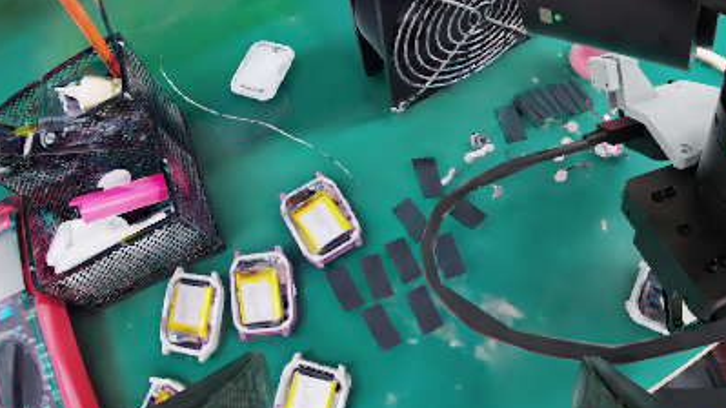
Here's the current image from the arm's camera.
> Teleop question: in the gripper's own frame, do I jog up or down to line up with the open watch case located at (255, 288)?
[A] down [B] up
A
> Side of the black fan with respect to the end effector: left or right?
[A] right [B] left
A
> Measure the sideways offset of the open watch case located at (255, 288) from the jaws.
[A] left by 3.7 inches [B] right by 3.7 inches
A
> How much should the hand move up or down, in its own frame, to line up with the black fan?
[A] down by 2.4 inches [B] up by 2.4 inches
B
